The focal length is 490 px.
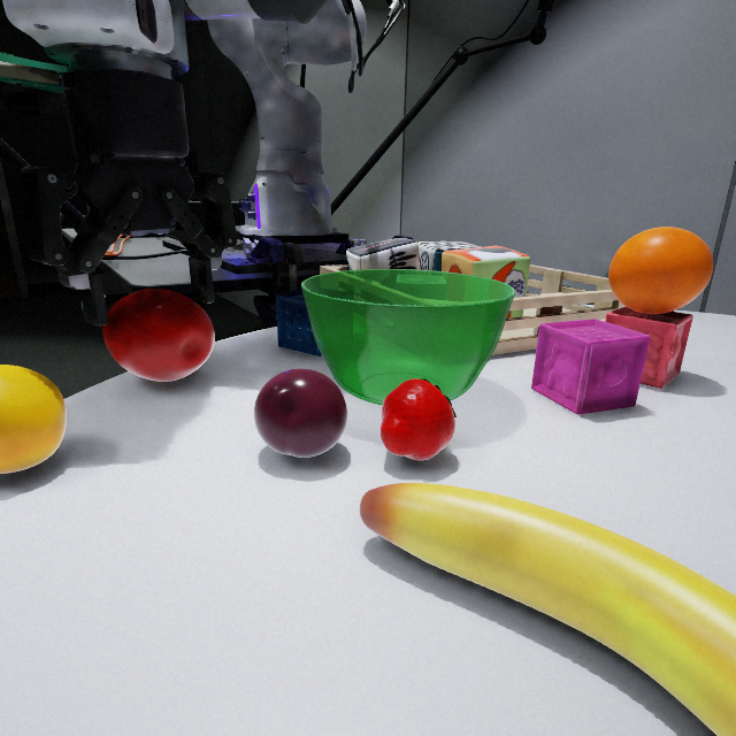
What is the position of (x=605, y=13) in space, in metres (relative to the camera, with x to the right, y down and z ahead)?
(0.625, -0.933, 1.299)

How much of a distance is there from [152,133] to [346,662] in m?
0.324

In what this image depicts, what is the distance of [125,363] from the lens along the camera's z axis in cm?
36.5

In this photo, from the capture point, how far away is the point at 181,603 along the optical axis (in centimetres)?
18.3

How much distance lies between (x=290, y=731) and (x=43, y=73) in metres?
0.363

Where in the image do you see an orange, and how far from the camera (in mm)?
(680, 267), 371 mm

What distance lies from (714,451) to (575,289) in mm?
384

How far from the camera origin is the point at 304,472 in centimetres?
27.1

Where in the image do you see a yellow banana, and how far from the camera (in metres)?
(593, 580), 0.158 metres

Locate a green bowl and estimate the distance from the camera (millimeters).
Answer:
(377, 327), 298 millimeters

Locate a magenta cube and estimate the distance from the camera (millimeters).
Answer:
(587, 358), 334 millimeters

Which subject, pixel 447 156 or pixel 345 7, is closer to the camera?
pixel 345 7

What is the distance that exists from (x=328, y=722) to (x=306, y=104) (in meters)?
0.862

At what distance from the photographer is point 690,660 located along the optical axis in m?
0.136

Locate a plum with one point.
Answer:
(284,419)

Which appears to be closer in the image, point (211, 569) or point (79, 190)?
point (211, 569)

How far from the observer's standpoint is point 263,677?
15.5 centimetres

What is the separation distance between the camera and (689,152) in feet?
3.920

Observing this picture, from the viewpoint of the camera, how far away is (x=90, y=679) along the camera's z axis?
0.504 feet

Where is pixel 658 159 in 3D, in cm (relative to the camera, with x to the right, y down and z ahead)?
(73.8, -53.0, 125.4)

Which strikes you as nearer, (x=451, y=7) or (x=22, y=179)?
(x=22, y=179)

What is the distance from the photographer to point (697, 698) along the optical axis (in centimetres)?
13.5

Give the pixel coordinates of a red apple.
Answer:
[165, 332]
